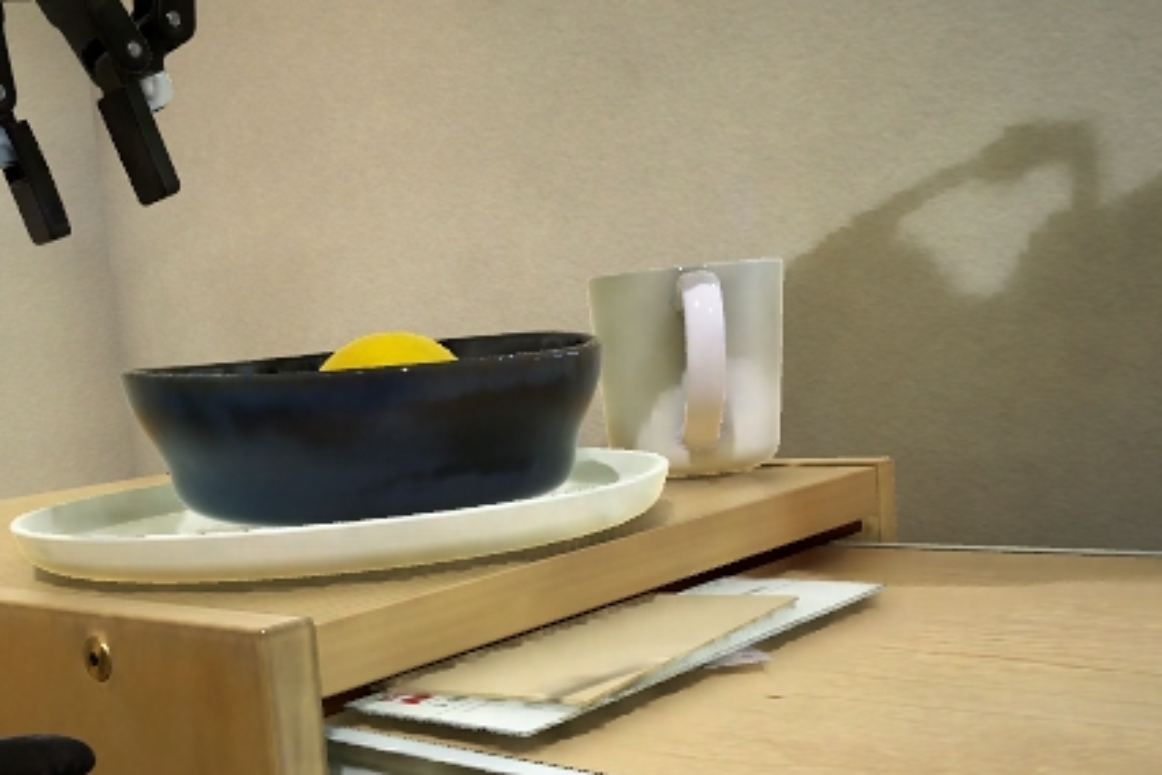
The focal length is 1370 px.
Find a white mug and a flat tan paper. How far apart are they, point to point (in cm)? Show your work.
White mug: pixel (677, 386), depth: about 62.1 cm
Flat tan paper: pixel (544, 667), depth: about 41.4 cm
Difference in the image plane: about 13.8 cm
Depth difference = 62.1 - 41.4 = 20.7 cm
Distance = sqrt(difference in the image plane^2 + depth difference^2) = sqrt(13.8^2 + 20.7^2) = 24.9 cm
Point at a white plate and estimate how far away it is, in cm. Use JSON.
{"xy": [66, 544], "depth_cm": 47.1}
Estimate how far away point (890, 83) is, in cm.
71.8
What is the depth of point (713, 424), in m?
0.603
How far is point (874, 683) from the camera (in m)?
0.401
